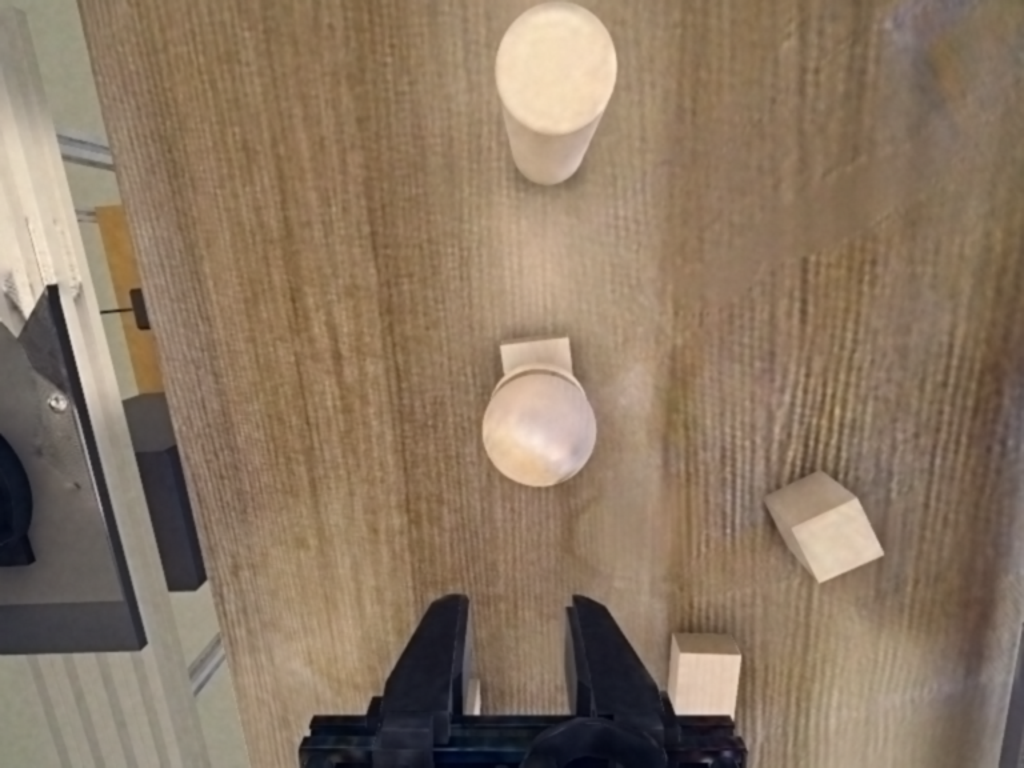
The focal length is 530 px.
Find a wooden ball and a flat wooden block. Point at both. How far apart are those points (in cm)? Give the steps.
Wooden ball: pixel (540, 423), depth ≈ 18.0 cm
Flat wooden block: pixel (511, 360), depth ≈ 22.4 cm
Difference in the image plane ≈ 2.5 cm
Depth difference = 22.4 − 18.0 = 4.4 cm
Distance = √(difference in the image plane² + depth difference²) = √(2.5² + 4.4²) = 5.1 cm
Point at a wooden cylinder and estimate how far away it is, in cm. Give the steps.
Pixel: (547, 115)
Opposite edges: (494, 65), (602, 114)
Apparent size = √((602 − 494)² + (114 − 65)²) = 119 px
Real size ≈ 2.9 cm
Depth = focal length × real size ÷ apparent size = 530 × 2.9 ÷ 119 = 12.9 cm
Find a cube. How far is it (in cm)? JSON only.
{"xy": [835, 520], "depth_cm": 21.9}
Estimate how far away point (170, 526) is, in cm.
54.8
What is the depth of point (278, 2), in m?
0.211
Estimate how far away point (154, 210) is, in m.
0.232
